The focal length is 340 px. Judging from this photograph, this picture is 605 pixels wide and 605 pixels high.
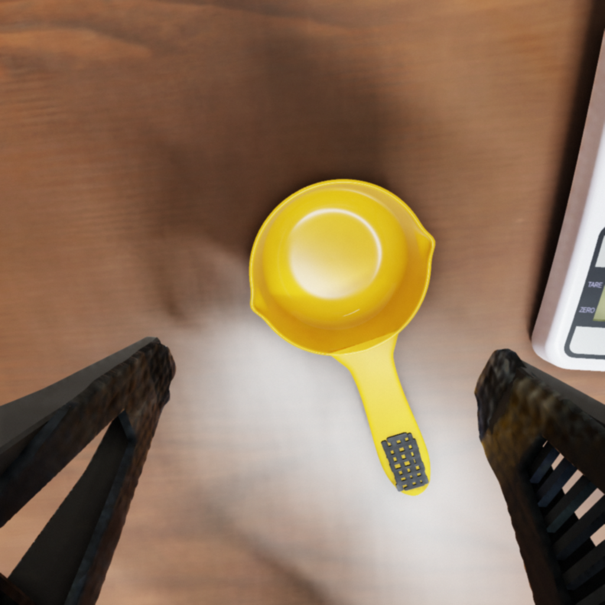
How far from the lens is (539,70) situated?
0.14 meters

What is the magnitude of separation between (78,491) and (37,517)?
0.15 metres

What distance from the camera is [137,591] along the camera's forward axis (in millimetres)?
187

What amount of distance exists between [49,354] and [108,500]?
0.12 m

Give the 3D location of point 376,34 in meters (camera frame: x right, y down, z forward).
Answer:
(0.029, -0.107, 0.137)

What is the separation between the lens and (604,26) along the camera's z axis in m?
0.14

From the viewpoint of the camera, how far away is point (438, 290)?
0.16m

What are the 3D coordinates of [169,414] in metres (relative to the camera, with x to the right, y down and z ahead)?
(-0.065, 0.055, 0.168)

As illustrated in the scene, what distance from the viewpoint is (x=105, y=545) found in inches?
2.96

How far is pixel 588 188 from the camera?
0.13 metres

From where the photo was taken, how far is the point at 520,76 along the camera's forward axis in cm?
14.0

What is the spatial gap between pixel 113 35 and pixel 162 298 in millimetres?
108

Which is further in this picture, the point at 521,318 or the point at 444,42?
the point at 521,318

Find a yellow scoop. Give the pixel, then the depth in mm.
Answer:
(322, 272), 151 mm

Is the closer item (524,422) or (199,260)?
(524,422)

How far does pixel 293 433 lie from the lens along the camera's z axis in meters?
0.17

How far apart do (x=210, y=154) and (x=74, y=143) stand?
5.7 cm
